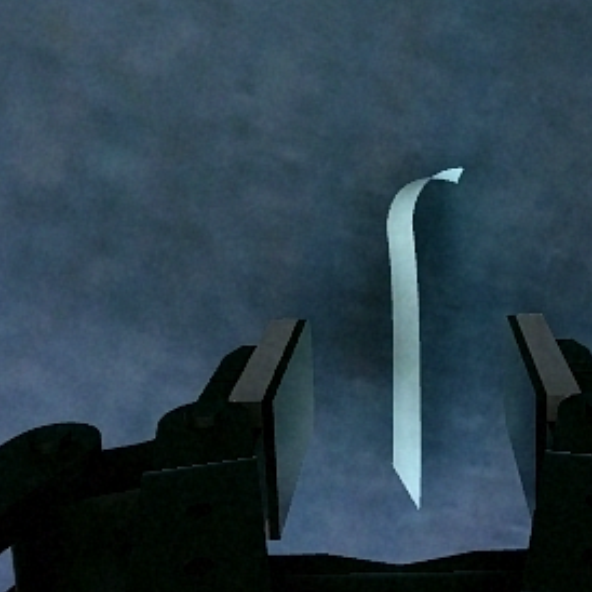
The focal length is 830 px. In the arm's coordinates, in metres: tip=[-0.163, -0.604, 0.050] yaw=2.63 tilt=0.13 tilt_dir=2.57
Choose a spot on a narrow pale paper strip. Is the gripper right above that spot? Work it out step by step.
Narrow pale paper strip: at (398, 212)
Going straight down, the gripper lands at: (391, 319)
Offset right in the image ≈ 0.001 m
Offset up in the image ≈ 0.026 m
Image right, in the arm's axes = (cos(yaw), sin(yaw)) = (cos(2.63), sin(2.63)) = (-0.872, 0.490)
Image up, in the arm's axes = (-sin(yaw), cos(yaw)) = (-0.490, -0.872)
Move = offset right × image right + offset up × image up = 0.001 × (-0.872, 0.490) + 0.026 × (-0.490, -0.872) = (-0.014, -0.022) m
Target = tip + move = (-0.163, -0.604) + (-0.014, -0.022) = (-0.177, -0.626) m
Length of the move = √((-0.014)² + (-0.022)²) = 0.026 m
Lined up (within 0.02 m)? 0.026 ≥ 0.02, so no
